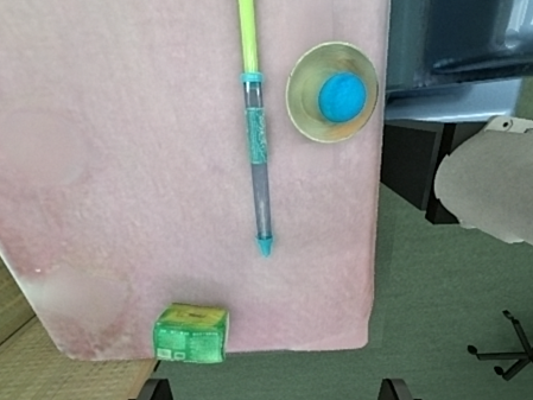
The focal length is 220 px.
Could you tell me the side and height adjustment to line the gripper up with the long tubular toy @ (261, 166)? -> left by 2.6 centimeters, then up by 2.5 centimeters
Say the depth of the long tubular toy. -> 33.4 centimeters
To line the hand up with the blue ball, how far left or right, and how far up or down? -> right by 8.3 centimeters, then up by 13.2 centimeters
